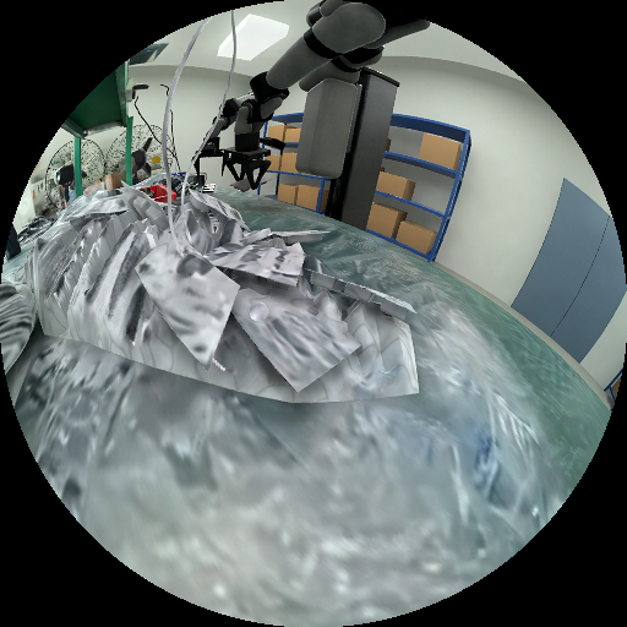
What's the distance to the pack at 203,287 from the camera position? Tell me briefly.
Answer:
The depth of the pack at 203,287 is 5 in.
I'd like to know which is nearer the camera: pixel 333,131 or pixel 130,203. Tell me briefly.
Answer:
Of the two, pixel 333,131 and pixel 130,203, the one nearest the camera is pixel 130,203.
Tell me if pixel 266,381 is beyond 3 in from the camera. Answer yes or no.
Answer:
Yes
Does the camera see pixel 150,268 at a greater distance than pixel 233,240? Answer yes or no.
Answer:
No
